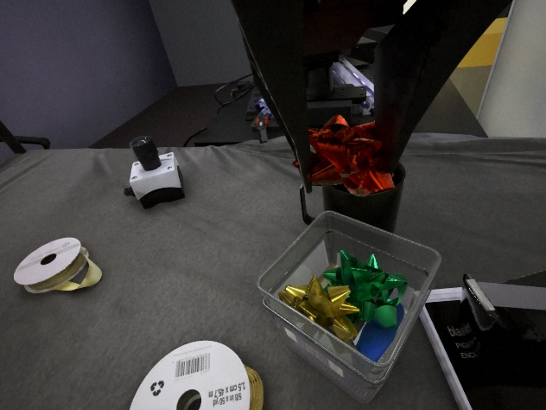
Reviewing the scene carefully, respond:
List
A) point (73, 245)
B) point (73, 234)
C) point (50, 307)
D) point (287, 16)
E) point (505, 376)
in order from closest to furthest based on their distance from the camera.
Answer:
point (287, 16) → point (505, 376) → point (50, 307) → point (73, 245) → point (73, 234)

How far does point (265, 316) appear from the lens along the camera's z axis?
0.978 ft

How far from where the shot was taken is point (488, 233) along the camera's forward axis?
0.338 metres

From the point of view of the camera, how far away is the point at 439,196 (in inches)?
15.74

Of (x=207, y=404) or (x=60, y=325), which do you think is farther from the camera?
(x=60, y=325)

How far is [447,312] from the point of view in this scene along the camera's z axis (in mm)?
256

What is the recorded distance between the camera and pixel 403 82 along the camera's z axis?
0.429 feet

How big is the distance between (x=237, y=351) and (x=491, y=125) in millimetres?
1752

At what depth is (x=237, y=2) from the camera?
0.079 m

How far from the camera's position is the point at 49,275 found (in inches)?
14.30

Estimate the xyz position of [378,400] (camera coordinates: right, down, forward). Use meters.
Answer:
(0.085, 0.157, 0.228)

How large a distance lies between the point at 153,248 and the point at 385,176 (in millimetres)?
348

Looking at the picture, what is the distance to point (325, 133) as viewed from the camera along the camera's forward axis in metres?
0.161

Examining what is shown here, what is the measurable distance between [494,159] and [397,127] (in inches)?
16.10

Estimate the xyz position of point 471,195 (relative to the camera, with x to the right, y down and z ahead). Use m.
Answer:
(0.273, -0.014, 0.392)

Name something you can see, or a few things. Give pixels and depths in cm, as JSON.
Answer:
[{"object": "red bow decoration", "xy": [352, 151], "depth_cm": 15.3}, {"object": "green bow decoration", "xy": [366, 288], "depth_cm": 21.3}, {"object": "white ribbon spool", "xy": [58, 272], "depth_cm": 36.5}, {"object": "clear bin", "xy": [368, 388], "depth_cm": 18.0}, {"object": "push-button box", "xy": [161, 182], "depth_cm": 46.2}]

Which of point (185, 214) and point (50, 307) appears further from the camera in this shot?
point (185, 214)

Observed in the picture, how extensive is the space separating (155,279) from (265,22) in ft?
1.126
